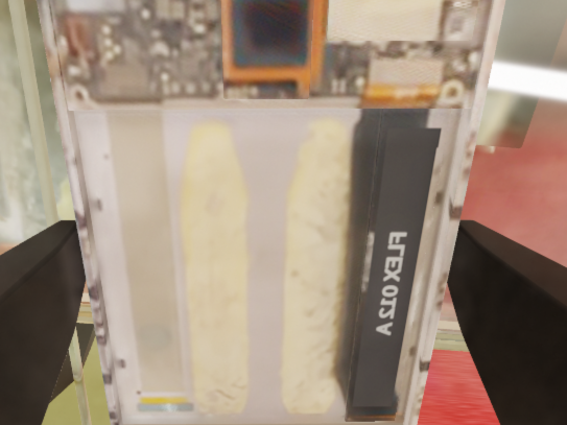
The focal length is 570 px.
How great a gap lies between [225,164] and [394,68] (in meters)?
0.032

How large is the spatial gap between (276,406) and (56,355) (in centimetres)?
5.5

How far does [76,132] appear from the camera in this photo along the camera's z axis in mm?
94

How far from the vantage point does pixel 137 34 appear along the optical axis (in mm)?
85

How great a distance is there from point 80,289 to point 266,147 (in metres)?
0.044

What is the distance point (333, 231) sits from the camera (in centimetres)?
10.8

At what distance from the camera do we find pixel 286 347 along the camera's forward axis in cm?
12.2

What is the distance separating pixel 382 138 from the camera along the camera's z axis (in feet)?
0.323

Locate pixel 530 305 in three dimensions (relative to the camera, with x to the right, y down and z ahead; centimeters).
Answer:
(3.5, 1.3, 8.5)

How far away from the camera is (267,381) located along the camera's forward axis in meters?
0.126

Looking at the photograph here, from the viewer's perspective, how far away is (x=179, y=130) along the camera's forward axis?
96 millimetres

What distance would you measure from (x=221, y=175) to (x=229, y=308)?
0.098 feet

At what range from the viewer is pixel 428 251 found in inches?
4.39

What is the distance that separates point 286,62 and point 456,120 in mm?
31

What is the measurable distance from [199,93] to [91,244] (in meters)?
0.036

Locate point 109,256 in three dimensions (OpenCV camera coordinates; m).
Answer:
(-0.033, 0.008, 0.108)

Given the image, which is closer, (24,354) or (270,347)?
(24,354)

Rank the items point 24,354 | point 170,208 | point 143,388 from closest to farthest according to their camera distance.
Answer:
point 24,354, point 170,208, point 143,388

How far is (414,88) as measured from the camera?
92 millimetres

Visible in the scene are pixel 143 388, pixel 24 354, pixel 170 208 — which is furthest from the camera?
pixel 143 388

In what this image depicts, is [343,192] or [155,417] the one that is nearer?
[343,192]

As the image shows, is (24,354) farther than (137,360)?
No

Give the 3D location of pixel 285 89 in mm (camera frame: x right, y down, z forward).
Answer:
(0, -19, 89)
